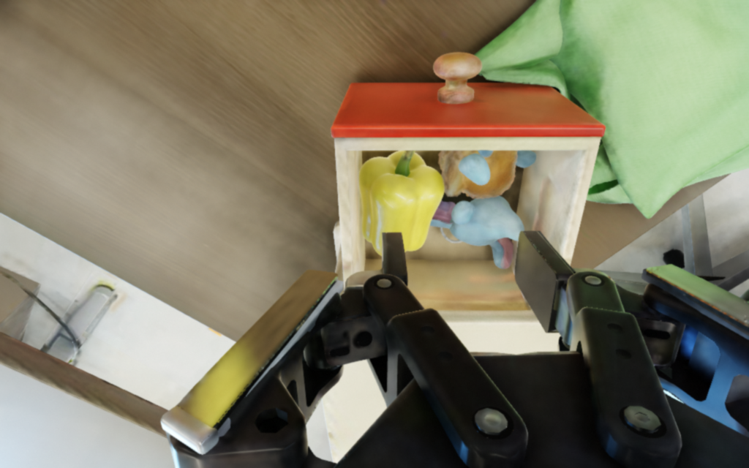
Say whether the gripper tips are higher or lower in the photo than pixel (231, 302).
The gripper tips are higher in the photo.
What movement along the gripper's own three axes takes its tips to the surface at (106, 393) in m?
Estimate: 0.189 m to the left, 0.113 m down and 0.044 m forward.
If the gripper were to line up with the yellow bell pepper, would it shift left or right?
It's left for the yellow bell pepper.
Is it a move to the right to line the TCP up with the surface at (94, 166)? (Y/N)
N
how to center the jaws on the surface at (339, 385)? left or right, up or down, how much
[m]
The offset is 0.052 m to the left and 0.106 m down.
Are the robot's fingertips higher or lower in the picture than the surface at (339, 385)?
The robot's fingertips are higher in the picture.
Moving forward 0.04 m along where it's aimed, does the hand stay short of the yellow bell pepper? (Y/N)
Y
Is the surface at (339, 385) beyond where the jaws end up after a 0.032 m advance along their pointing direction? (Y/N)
Y
